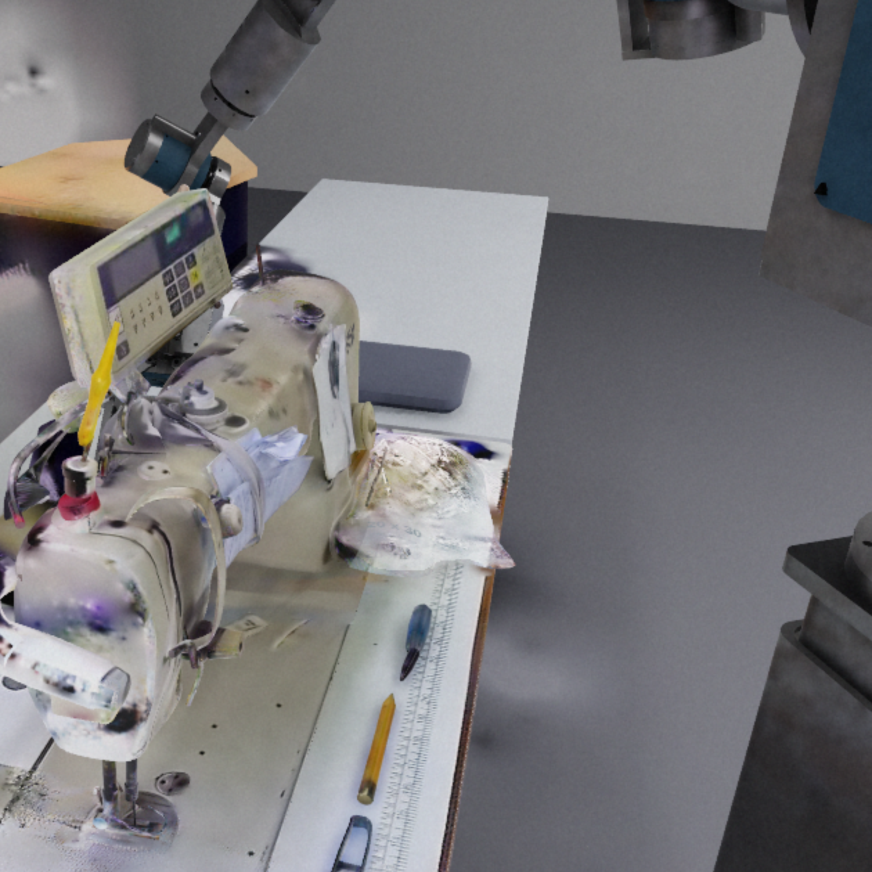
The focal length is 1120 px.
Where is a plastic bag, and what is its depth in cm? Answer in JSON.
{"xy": [407, 518], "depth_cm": 105.8}
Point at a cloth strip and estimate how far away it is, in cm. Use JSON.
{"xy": [230, 446], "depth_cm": 72.1}
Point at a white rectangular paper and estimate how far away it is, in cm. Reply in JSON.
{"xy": [341, 439], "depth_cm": 93.1}
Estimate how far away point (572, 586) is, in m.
2.400
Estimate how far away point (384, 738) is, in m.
0.808
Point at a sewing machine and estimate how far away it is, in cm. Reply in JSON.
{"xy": [121, 573], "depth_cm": 60.3}
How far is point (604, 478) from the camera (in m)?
2.854
